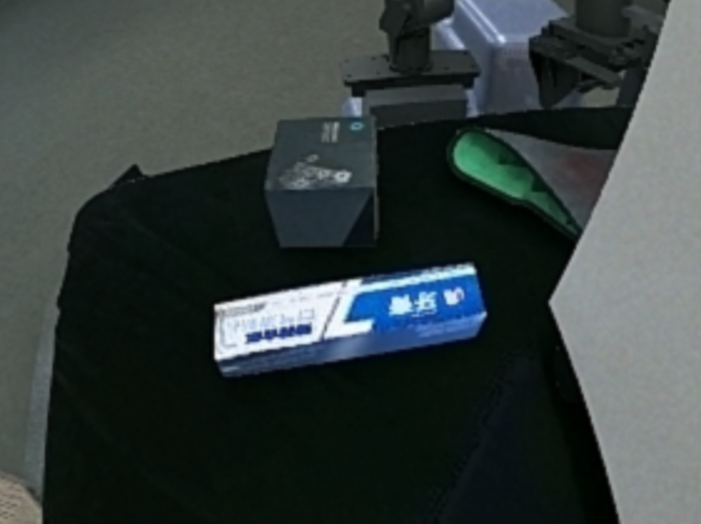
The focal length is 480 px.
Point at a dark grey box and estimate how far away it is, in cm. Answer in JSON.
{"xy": [308, 200], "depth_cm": 44.0}
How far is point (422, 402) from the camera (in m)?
0.403
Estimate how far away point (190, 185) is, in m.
0.578
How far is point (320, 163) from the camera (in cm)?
44.1
